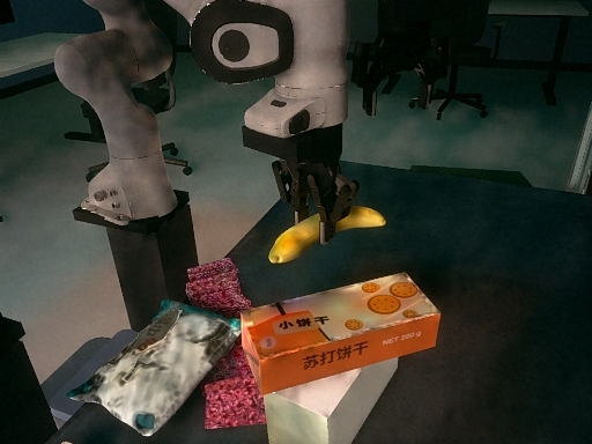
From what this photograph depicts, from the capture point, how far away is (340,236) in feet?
3.449

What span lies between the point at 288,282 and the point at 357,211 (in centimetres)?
26.2

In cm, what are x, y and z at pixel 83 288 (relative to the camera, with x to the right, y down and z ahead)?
(-90.9, 28.5, 212.4)

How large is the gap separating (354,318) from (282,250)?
12.5 cm

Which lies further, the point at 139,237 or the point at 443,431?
the point at 139,237

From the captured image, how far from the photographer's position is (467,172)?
5.946 ft

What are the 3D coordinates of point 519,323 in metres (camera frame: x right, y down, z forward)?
(0.364, 0.164, 0.805)

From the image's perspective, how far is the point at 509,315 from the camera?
0.823 meters

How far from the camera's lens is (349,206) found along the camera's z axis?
641mm

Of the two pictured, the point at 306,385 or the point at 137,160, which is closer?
the point at 306,385

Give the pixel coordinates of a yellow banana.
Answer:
(290, 250)

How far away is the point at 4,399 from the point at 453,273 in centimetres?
79.2

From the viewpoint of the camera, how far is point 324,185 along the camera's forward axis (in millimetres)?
632

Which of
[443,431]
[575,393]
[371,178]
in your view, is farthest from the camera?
[371,178]

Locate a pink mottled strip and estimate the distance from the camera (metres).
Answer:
[195,298], 0.874 metres

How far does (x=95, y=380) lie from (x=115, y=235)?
506 millimetres

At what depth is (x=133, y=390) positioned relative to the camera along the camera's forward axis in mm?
652

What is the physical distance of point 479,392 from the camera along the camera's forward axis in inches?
27.01

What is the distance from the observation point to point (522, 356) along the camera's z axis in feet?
2.434
